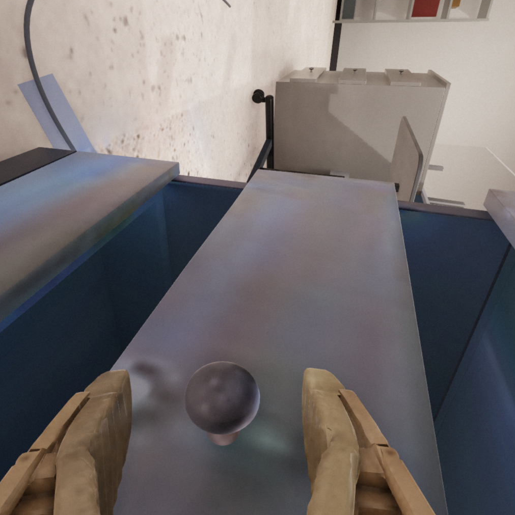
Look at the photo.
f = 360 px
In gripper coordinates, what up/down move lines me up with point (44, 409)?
Down by 212 millimetres

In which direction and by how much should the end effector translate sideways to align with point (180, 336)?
Left by 21 millimetres

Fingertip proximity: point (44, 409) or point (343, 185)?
Point (343, 185)

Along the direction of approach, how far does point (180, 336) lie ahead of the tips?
51 millimetres

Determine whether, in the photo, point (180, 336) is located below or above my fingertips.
Above

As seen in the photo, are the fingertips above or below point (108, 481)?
Above

